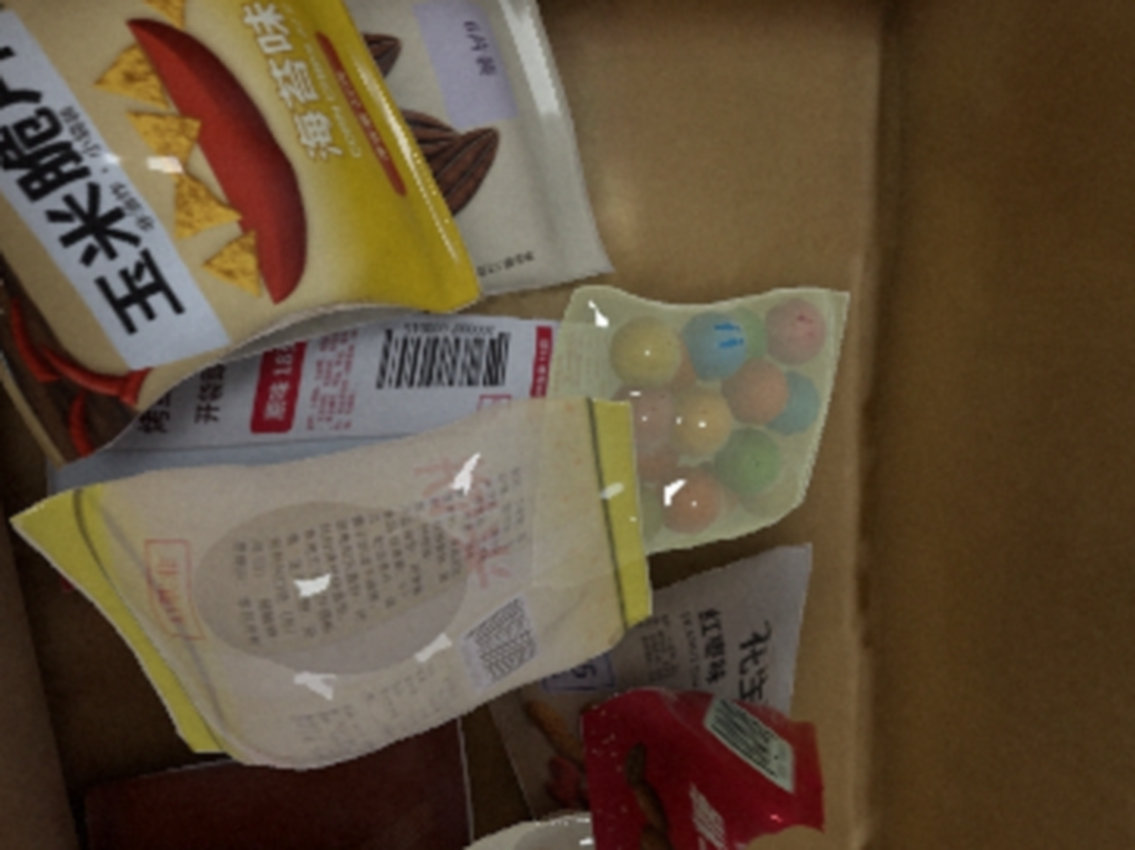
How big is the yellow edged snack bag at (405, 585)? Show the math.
True size ≈ 12.5 cm
Endpoints: (126, 640), (642, 539)
Size in pixels = √((642 - 126)² + (640 - 539)²) = 526 px
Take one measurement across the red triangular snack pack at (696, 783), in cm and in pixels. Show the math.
True size ≈ 6.2 cm
Endpoints: (589, 799), (820, 766)
Size in pixels = √((820 - 589)² + (799 - 766)²) = 233 px
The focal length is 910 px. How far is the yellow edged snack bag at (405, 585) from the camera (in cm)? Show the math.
Depth = focal length · true size / size in pixels = 910 · 12.5 / 526 = 21.6 cm
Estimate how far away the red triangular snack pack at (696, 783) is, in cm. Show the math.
Depth = focal length · true size / size in pixels = 910 · 6.2 / 233 = 24.2 cm
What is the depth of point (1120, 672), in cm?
22.6
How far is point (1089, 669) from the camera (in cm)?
23.5
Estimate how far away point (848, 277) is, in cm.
27.8
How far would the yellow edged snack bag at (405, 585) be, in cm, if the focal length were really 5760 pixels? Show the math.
Depth = focal length · true size / size in pixels = 5760 · 12.5 / 526 = 136.9 cm
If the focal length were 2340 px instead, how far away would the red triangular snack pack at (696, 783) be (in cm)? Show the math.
Depth = focal length · true size / size in pixels = 2340 · 6.2 / 233 = 62.3 cm
